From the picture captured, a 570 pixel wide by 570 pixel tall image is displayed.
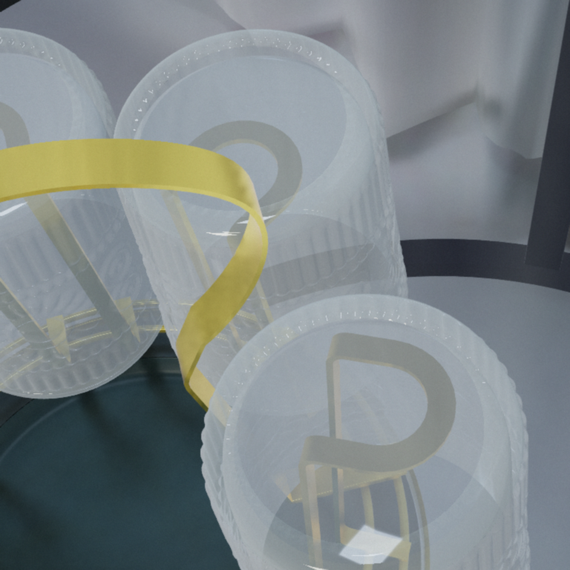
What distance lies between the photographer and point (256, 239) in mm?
256

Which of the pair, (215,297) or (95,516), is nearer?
(215,297)

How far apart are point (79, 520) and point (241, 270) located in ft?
0.57

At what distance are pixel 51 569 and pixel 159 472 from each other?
2.01 inches

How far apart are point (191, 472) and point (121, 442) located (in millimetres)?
30

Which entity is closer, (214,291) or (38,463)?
(214,291)

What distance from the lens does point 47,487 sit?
41.1 cm

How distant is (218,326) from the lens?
0.27m

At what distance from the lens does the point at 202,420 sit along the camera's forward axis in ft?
1.38

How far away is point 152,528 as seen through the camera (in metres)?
0.40

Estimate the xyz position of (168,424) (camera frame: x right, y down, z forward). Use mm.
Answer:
(-44, 53, 421)

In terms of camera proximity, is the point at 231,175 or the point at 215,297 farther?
the point at 215,297

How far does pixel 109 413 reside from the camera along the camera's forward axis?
425 mm

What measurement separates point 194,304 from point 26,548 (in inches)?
6.37

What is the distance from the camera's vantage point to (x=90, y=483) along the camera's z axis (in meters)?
0.41

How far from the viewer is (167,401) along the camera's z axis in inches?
16.77

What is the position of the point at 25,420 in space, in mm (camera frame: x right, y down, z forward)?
(-99, 52, 424)
